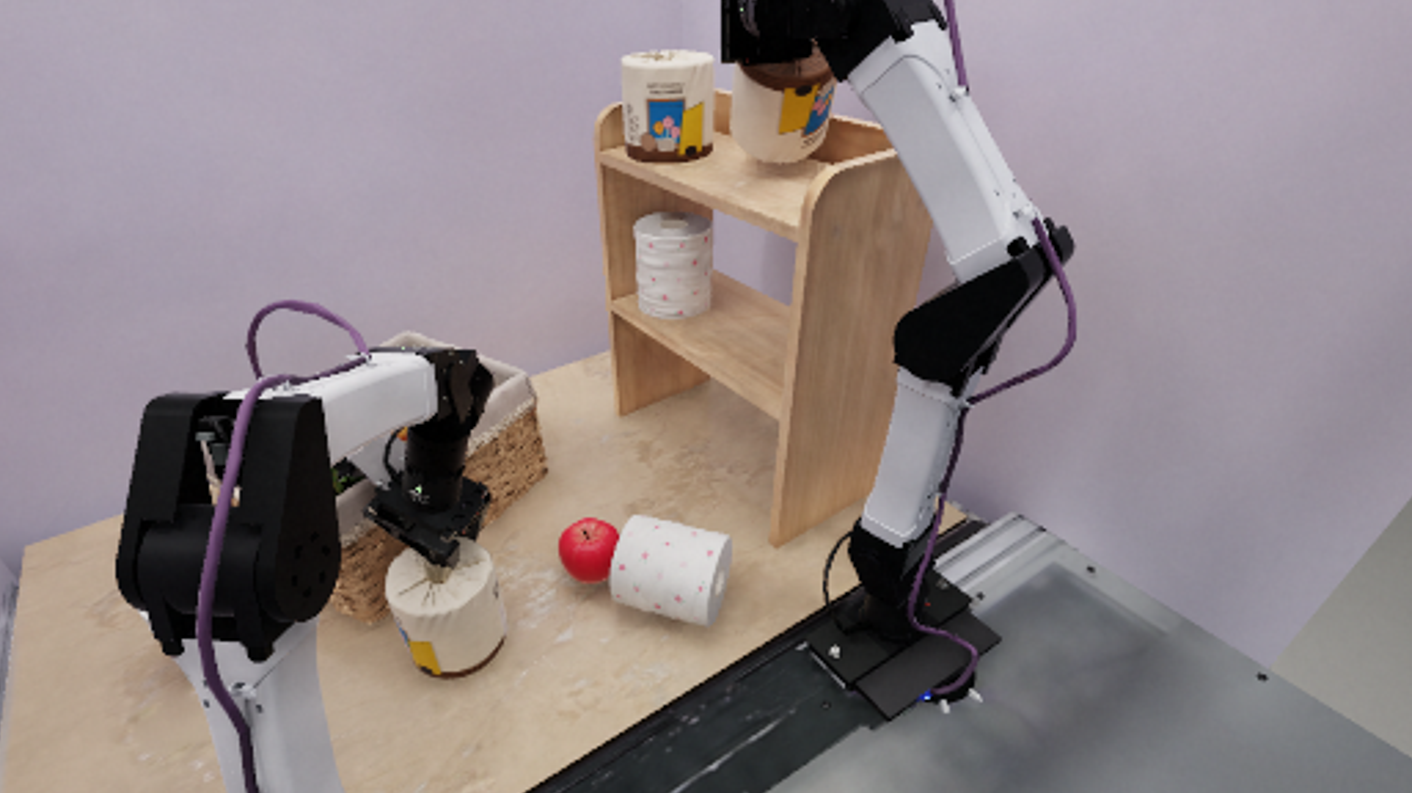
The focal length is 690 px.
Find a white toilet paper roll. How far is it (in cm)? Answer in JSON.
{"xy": [678, 560], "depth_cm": 76.9}
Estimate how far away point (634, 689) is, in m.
0.753
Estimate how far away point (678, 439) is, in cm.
111.6
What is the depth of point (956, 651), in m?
0.763
